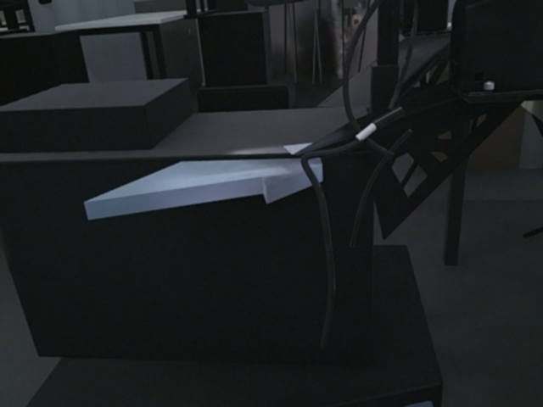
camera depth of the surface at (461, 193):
1.500 m
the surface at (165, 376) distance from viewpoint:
0.853 m
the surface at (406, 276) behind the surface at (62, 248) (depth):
0.270 m
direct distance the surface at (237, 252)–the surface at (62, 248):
0.295 m
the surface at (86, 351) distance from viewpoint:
0.901 m
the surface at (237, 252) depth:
0.774 m
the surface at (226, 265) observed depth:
0.787 m
